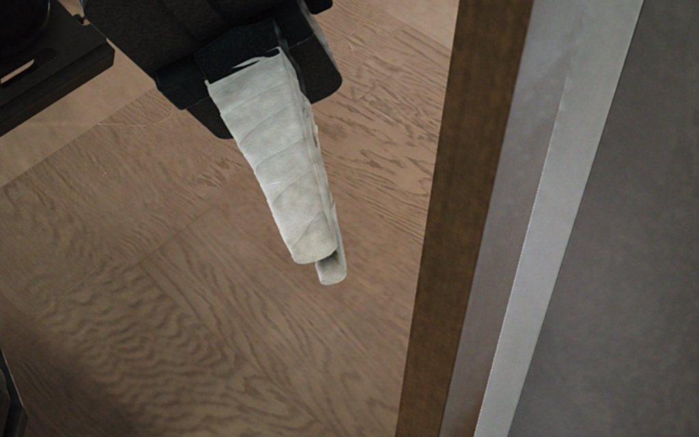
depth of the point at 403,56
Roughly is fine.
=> 145 cm.
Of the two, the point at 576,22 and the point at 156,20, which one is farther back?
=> The point at 576,22.
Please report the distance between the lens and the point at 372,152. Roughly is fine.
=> 133 cm.
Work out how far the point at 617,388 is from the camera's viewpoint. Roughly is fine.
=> 43 cm.
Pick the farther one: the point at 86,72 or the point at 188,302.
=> The point at 188,302.
